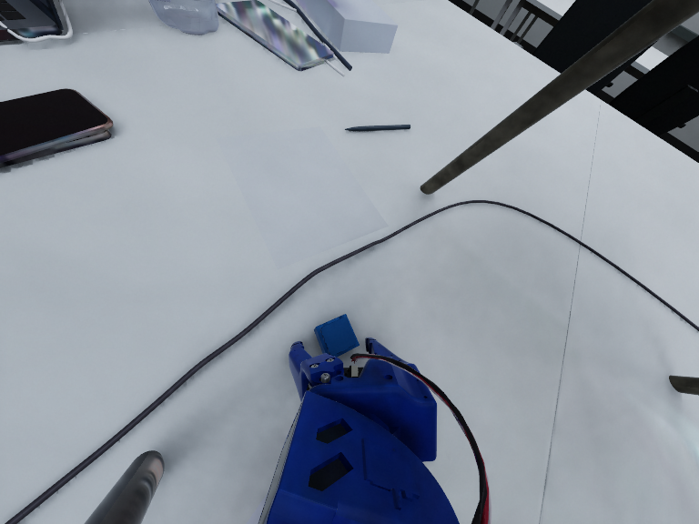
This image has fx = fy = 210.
Question: distance from camera to the blue block located at (333,344)?
Answer: 0.183 m

Question: Tell me the distance between the camera and the black cable located at (119,435).
Answer: 0.143 m

Question: How far off is the phone located at (59,107) from whoever took this picture?
Answer: 0.226 m

Question: What's the depth of the spot at (157,76) in this frame?
Answer: 0.300 m

Question: How far back from the spot at (177,428) is the spot at (582,479) along the optical axis?
Answer: 0.055 m

Question: Please identify which of the spot at (293,172) and the spot at (143,462) is nearest the camera.
Answer: the spot at (143,462)

Question: How far into the scene is the spot at (587,379), counting from the camera?
Answer: 0.261 m

